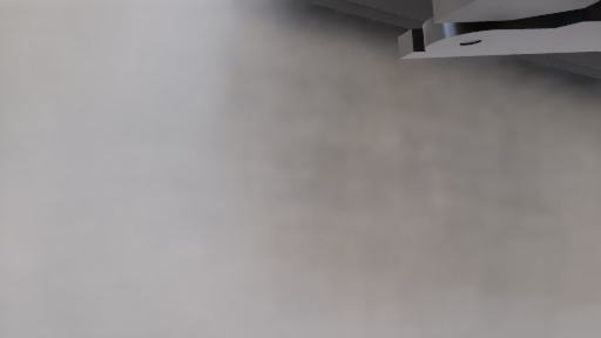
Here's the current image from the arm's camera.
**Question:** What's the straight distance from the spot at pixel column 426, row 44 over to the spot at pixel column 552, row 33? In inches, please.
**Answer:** 0.7

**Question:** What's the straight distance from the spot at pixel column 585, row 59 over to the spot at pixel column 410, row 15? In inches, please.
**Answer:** 3.0

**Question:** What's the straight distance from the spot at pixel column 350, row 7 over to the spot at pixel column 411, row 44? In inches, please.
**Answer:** 4.8

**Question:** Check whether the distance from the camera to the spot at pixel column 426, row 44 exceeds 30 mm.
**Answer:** Yep

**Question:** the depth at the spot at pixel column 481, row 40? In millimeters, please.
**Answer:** 63

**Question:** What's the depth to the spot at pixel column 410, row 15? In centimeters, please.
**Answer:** 17.0

